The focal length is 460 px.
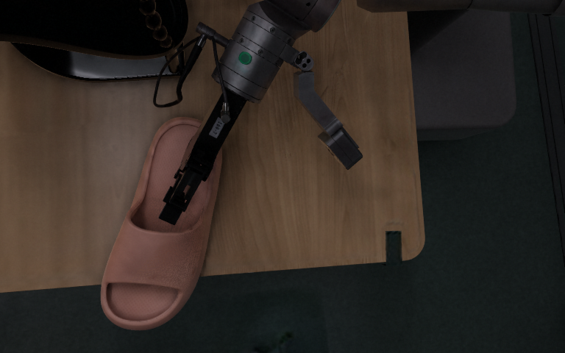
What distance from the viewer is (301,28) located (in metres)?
0.448

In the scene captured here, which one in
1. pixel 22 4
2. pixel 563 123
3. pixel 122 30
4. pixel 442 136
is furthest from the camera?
pixel 563 123

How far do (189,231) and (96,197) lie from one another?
0.469ft

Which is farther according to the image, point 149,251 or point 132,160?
point 132,160

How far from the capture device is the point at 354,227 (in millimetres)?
614

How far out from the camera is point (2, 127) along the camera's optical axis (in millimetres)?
564

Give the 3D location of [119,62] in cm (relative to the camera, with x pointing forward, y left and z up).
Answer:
(57.6, 20.4, 14.2)

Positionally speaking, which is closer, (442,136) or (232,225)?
(232,225)

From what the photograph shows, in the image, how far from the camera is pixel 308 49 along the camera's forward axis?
62.1 centimetres

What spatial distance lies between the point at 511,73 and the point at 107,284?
0.952 m

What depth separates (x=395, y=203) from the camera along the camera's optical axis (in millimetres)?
623

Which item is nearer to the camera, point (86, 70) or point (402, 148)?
point (86, 70)

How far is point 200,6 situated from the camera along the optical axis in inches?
23.85

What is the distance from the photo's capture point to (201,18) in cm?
60.5

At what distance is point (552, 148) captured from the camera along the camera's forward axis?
1.322 meters

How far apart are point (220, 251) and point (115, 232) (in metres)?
0.132

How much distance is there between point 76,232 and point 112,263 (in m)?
0.083

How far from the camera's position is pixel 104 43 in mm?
458

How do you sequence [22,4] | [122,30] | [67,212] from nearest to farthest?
[22,4], [122,30], [67,212]

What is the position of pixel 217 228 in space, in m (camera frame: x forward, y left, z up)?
(0.590, 0.083, -0.066)

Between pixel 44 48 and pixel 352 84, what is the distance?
0.392 m

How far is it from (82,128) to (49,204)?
0.102 meters

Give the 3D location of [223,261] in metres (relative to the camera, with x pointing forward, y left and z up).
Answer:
(0.588, 0.076, -0.108)
